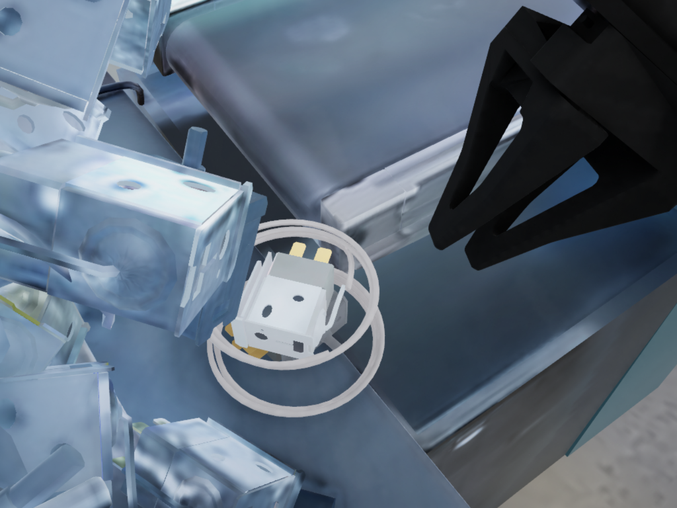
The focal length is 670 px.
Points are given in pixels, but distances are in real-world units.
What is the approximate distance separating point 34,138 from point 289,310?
0.519ft

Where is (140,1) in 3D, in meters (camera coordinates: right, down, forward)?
(-0.043, -0.055, 0.147)

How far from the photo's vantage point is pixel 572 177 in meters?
0.724

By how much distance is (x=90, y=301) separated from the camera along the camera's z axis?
126 mm

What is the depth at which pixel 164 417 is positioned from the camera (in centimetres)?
31.6

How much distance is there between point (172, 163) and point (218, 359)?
18.6 cm

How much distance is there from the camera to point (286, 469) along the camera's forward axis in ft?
0.717

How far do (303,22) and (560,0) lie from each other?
0.182 meters

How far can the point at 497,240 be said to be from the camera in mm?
263

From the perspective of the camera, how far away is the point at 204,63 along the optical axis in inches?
17.06

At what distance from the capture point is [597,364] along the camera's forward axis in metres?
0.704

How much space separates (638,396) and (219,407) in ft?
3.143

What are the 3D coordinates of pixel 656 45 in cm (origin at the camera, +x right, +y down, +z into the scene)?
(9.0, -5.9, 19.1)

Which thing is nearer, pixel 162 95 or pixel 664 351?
pixel 162 95

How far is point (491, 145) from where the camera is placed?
25.4 cm

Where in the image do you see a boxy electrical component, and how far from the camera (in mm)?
(299, 307), 301 mm

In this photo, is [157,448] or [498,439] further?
[498,439]

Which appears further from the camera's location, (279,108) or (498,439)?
(498,439)
